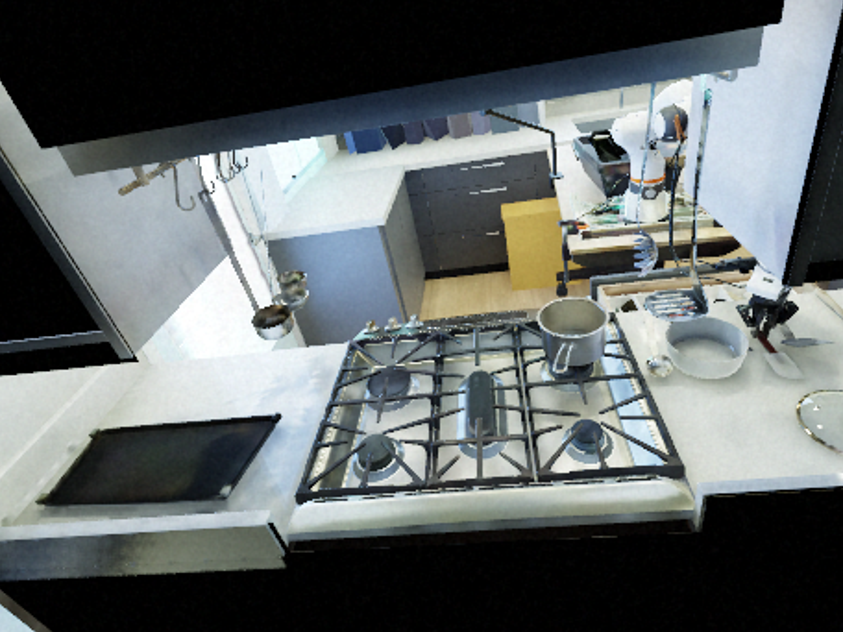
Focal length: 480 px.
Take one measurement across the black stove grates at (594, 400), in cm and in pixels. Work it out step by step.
Actual span: about 27.4 cm
Opposite edges: (526, 410), (650, 393)
Span in the image = sqrt((650 - 526)^2 + (410 - 393)^2) = 125 px
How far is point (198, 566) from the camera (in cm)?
94.6
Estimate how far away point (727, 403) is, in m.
1.048
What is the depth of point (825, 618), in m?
0.953
